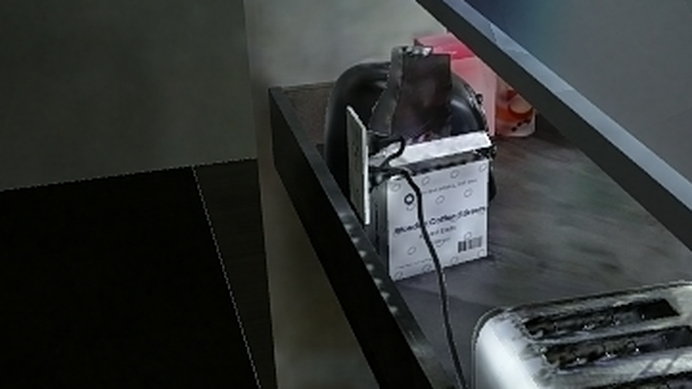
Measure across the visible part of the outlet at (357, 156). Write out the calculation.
True size ~ 11.8 cm
Edge pixels: (356, 113), (360, 217)
Size in pixels = sqrt((360 - 356)**2 + (217 - 113)**2) = 104 px
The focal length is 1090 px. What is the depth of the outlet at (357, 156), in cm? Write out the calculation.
Depth = focal length * true size / size in pixels = 1090 * 11.8 / 104 = 123.7 cm
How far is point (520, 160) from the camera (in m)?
1.721
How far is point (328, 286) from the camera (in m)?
1.935
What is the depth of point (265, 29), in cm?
169.3
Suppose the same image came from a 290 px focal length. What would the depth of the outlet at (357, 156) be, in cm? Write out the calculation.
Depth = focal length * true size / size in pixels = 290 * 11.8 / 104 = 32.9 cm
